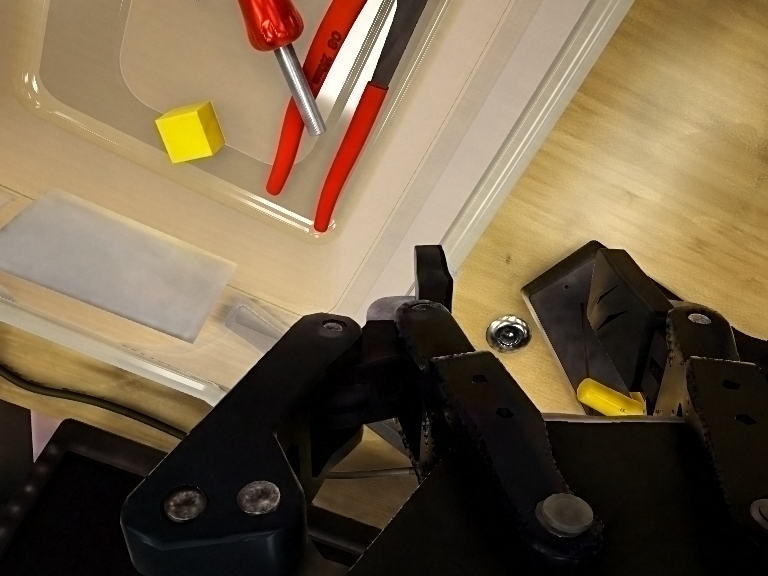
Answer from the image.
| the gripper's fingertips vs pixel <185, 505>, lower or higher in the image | Higher |
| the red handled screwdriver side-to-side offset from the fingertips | Left: 9.2 centimetres |
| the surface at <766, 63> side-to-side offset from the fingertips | Right: 16.2 centimetres |
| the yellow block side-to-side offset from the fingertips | Left: 14.6 centimetres |
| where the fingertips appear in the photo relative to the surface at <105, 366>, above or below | Above |
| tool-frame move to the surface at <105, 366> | Left: 25.4 centimetres, down: 18.9 centimetres and forward: 21.9 centimetres |
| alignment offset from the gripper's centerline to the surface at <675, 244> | Right: 14.0 centimetres and down: 7.4 centimetres |
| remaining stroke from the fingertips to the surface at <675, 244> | 19.5 centimetres |
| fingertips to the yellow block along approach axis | 17.7 centimetres |
